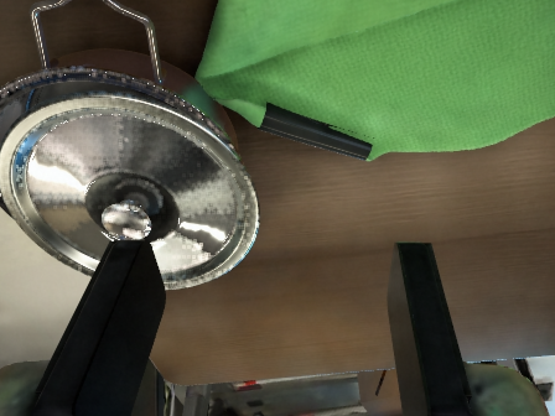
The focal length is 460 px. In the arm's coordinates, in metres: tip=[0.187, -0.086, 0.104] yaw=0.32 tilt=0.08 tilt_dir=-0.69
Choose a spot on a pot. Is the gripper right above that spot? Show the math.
Pot: pixel (176, 87)
Spot straight below the gripper: (280, 59)
Error right in the image ≈ -0.036 m
Error up in the image ≈ -0.002 m
Image right, in the arm's axes = (cos(yaw), sin(yaw)) = (cos(0.32), sin(0.32)) = (0.949, 0.315)
Image up, in the arm's axes = (-sin(yaw), cos(yaw)) = (-0.315, 0.949)
Move = error right × image right + error up × image up = -0.036 × (0.949, 0.315) + (-0.002) × (-0.315, 0.949) = (-0.034, -0.013) m
Target = tip + move = (0.187, -0.086) + (-0.034, -0.013) = (0.153, -0.099) m
Distance to move = √((-0.034)² + (-0.013)²) = 0.036 m
Lined up (within 0.02 m)? 0.036 ≥ 0.02, so no
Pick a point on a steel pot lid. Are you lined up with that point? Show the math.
Steel pot lid: pixel (114, 187)
Spot straight below the gripper: (280, 59)
Error right in the image ≈ -0.064 m
Error up in the image ≈ -0.035 m
Image right, in the arm's axes = (cos(yaw), sin(yaw)) = (cos(0.32), sin(0.32)) = (0.949, 0.315)
Image up, in the arm's axes = (-sin(yaw), cos(yaw)) = (-0.315, 0.949)
Move = error right × image right + error up × image up = -0.064 × (0.949, 0.315) + (-0.035) × (-0.315, 0.949) = (-0.050, -0.053) m
Target = tip + move = (0.187, -0.086) + (-0.050, -0.053) = (0.137, -0.139) m
Distance to move = √((-0.050)² + (-0.053)²) = 0.073 m
Lined up (within 0.02 m)? 0.073 ≥ 0.02, so no
